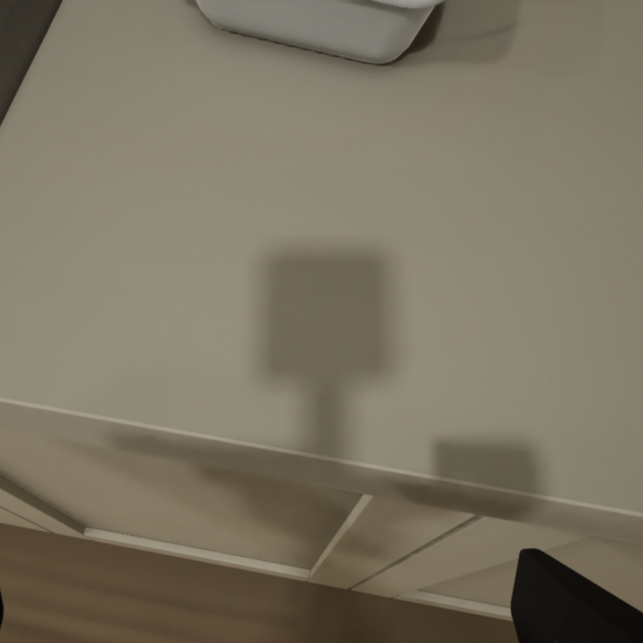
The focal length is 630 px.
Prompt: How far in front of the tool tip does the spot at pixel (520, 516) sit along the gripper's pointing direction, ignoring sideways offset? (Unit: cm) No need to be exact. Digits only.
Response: 10

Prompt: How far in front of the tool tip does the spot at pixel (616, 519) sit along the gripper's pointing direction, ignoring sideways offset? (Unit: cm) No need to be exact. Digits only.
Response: 8

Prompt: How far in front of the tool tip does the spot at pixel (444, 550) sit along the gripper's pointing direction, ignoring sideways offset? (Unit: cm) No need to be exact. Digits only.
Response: 29

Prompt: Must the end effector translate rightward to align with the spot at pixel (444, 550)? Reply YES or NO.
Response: YES.

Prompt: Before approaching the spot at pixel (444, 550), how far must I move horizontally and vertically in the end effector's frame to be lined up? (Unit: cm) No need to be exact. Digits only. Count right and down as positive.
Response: 13, 25

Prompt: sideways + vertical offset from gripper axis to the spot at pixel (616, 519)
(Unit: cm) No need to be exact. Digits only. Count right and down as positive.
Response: 12, 5

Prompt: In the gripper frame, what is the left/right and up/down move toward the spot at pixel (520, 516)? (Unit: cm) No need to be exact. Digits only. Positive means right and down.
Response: 9, 7

